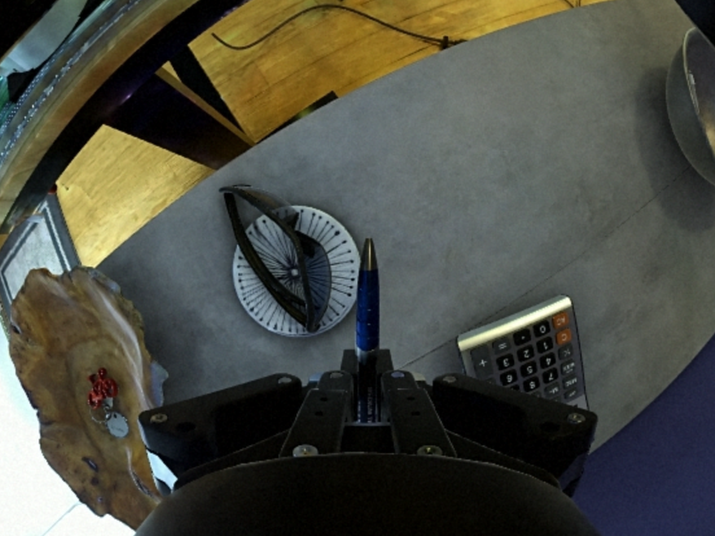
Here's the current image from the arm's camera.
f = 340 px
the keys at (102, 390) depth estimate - 26.5 centimetres
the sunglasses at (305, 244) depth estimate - 23.2 centimetres
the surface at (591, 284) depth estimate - 26.4 centimetres
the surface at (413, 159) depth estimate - 25.9 centimetres
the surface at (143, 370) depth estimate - 23.4 centimetres
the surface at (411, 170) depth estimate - 26.0 centimetres
